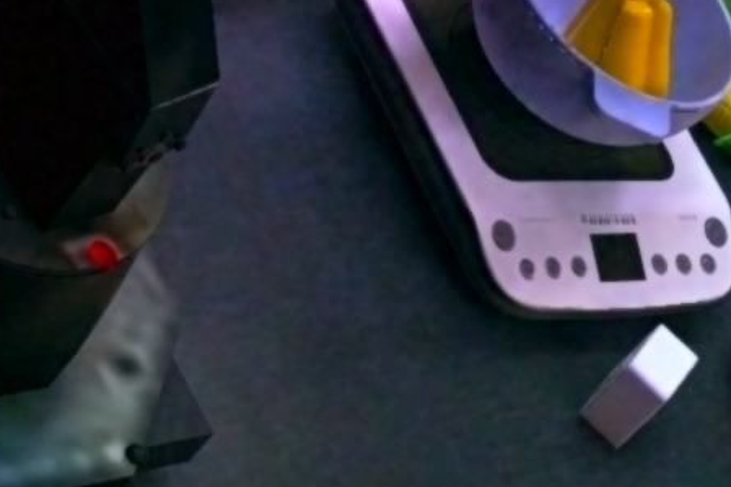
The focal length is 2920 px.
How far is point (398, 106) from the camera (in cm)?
122.5
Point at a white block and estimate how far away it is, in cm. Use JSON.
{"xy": [666, 364], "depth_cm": 118.0}
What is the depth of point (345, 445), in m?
1.113
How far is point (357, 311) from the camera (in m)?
1.165
